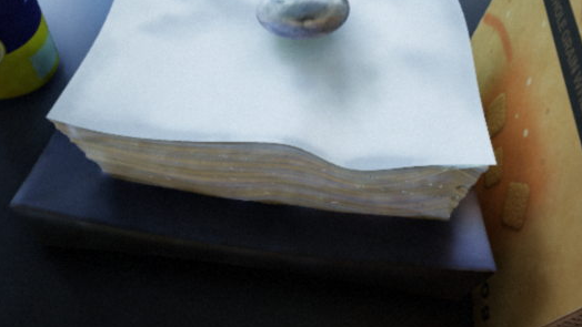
Q: Say the depth of the black napkin holder at (106, 205).
A: 20.8 centimeters
Q: Could you estimate how far pixel (504, 28) is from the camera?
A: 25.8 centimeters
Q: Range to pixel (413, 238)?
A: 21.6 centimeters
Q: What's the spatial distance between the black napkin holder at (106, 205) and the metal weight at (294, 16)?
A: 11.8 centimeters
Q: Range to the metal weight at (294, 16)?
A: 19.6 centimeters
